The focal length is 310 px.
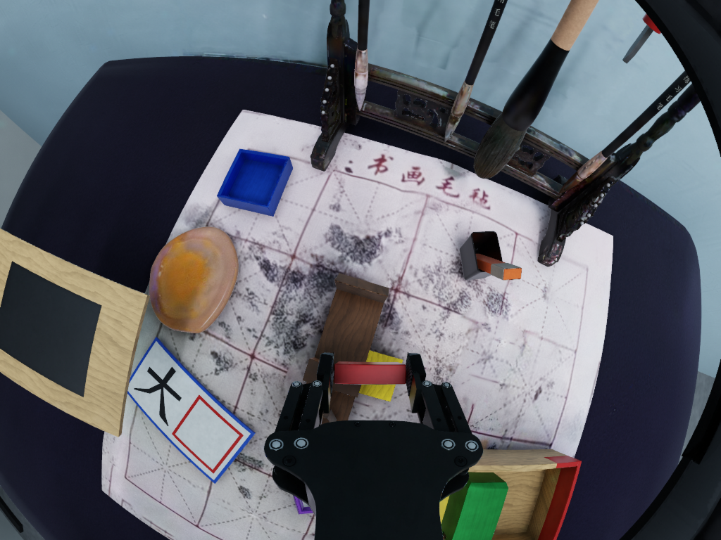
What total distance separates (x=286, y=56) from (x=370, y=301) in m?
0.369

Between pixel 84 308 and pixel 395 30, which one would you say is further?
pixel 395 30

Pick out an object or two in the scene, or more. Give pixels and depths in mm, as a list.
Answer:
- dark wooden brush rack (436, 97): 221 mm
- black brush (362, 76): 220 mm
- large thick brush (508, 129): 191 mm
- card (206, 437): 237 mm
- tray (251, 176): 302 mm
- wooden box lid (96, 328): 137 mm

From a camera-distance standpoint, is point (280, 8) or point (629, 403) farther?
point (280, 8)

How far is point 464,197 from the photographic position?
0.308 meters

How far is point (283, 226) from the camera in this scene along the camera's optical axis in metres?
0.297

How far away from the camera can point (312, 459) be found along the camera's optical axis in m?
0.105

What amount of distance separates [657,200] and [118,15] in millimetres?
948

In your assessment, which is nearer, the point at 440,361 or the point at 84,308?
the point at 84,308

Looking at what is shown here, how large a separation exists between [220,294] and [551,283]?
330mm

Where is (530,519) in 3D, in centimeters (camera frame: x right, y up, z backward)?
(17.3, -25.4, -21.4)

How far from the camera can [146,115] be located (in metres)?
0.343

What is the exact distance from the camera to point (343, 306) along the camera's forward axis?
262 mm

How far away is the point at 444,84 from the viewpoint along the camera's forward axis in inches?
13.46

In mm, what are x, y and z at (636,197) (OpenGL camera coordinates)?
(415, 108, -333)

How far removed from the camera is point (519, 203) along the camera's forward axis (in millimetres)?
310

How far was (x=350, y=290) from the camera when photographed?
0.824 ft
